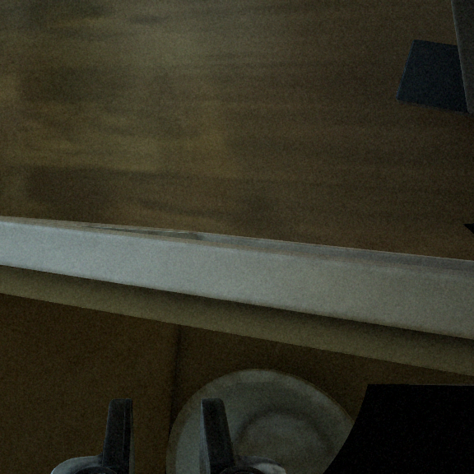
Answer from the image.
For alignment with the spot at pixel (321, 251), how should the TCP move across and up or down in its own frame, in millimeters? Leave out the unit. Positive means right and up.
+110, -15

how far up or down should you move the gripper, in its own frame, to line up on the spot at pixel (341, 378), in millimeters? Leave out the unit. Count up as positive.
-103

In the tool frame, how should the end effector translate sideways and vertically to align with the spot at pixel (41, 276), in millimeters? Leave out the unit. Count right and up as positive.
-53, +16

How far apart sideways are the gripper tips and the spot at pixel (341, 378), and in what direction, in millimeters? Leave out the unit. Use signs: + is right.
+125

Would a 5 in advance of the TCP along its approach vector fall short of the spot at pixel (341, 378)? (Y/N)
Y

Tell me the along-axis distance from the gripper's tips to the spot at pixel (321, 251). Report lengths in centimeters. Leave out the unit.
26.5

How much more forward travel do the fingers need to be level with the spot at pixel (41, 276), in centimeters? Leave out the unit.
9.9

